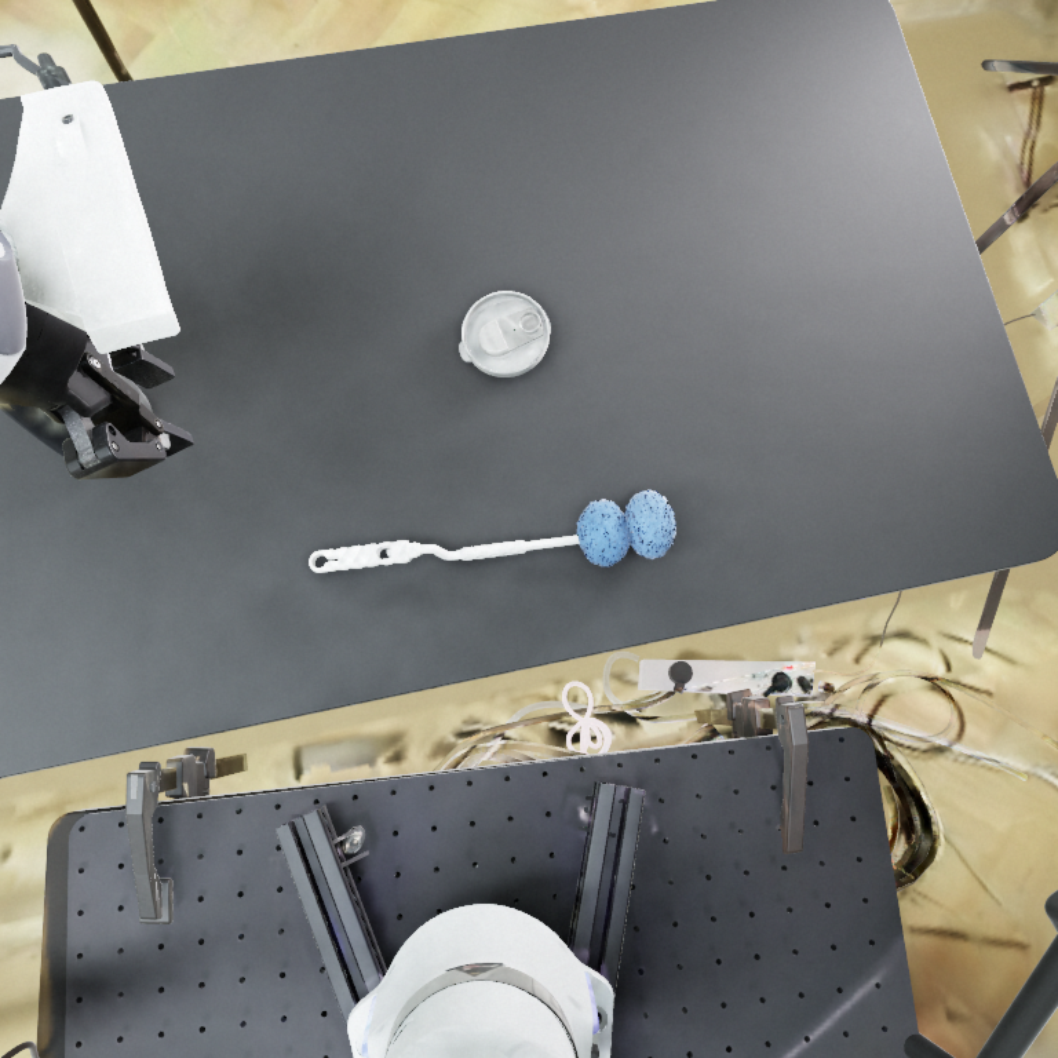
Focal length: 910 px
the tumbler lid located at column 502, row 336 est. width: 0.09 m
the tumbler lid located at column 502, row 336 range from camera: 0.90 m
